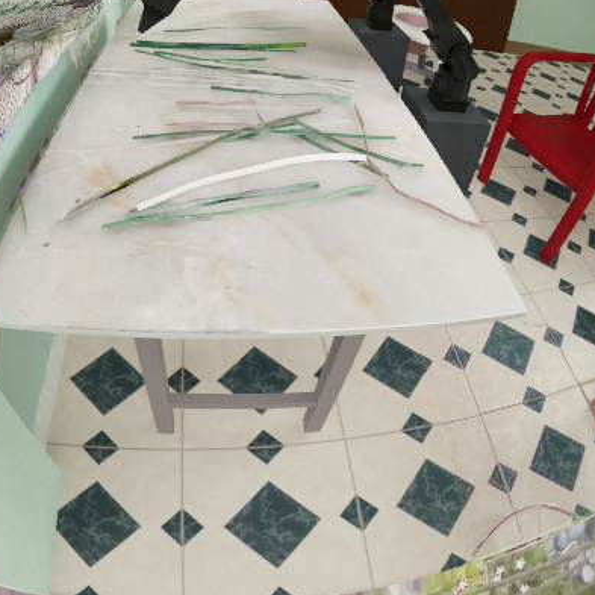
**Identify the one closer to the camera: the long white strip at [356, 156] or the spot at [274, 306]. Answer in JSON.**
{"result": "spot at [274, 306]"}

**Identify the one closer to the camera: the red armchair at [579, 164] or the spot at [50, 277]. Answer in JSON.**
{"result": "spot at [50, 277]"}

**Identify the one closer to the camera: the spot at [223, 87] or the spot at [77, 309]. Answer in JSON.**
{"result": "spot at [77, 309]"}

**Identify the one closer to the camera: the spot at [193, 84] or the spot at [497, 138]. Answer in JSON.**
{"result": "spot at [193, 84]"}

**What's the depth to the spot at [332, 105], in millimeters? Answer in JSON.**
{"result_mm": 747}

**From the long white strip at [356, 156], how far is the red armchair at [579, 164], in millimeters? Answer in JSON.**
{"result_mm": 1000}

